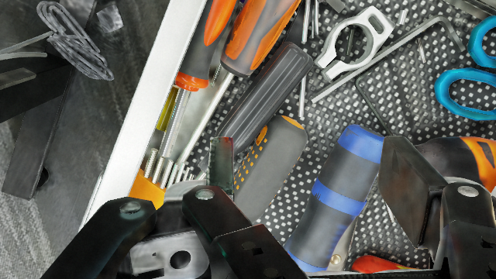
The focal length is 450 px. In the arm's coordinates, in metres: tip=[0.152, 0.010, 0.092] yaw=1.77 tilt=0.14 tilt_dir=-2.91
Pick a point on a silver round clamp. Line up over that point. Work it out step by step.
Silver round clamp: pixel (381, 32)
Going straight down, the gripper lands at: (271, 97)
Error right in the picture: about 0.071 m
Error up in the picture: about 0.040 m
Picture right, in the arm's axes = (cos(yaw), sin(yaw)) = (cos(1.77), sin(1.77)) = (-0.198, 0.980)
Picture up, in the arm's axes = (-sin(yaw), cos(yaw)) = (-0.980, -0.198)
Move = error right * picture right + error up * picture up = 0.071 * (-0.198, 0.980) + 0.040 * (-0.980, -0.198) = (-0.053, 0.062) m
Target = tip + move = (0.152, 0.010) + (-0.053, 0.062) = (0.099, 0.072) m
Distance to move = sqrt((-0.053)^2 + 0.062^2) = 0.082 m
Already lined up (within 0.02 m)? 0.082 >= 0.02, so no
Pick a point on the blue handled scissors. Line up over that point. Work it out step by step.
Blue handled scissors: pixel (464, 111)
Going straight down, the gripper lands at: (271, 97)
Error right in the picture: about 0.137 m
Error up in the picture: about -0.014 m
Picture right, in the arm's axes = (cos(yaw), sin(yaw)) = (cos(1.77), sin(1.77)) = (-0.198, 0.980)
Picture up, in the arm's axes = (-sin(yaw), cos(yaw)) = (-0.980, -0.198)
Move = error right * picture right + error up * picture up = 0.137 * (-0.198, 0.980) + (-0.014) * (-0.980, -0.198) = (-0.013, 0.137) m
Target = tip + move = (0.152, 0.010) + (-0.013, 0.137) = (0.139, 0.147) m
Distance to move = sqrt((-0.013)^2 + 0.137^2) = 0.138 m
Already lined up (within 0.02 m)? 0.138 >= 0.02, so no
